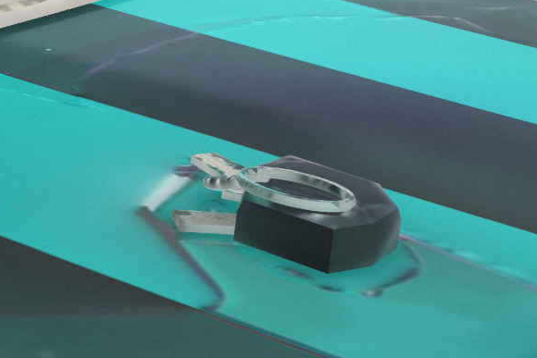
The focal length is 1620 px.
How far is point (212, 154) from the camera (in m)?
0.41
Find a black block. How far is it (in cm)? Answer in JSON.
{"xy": [358, 234], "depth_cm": 35.6}
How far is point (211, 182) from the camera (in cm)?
38.5
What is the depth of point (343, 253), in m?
0.35
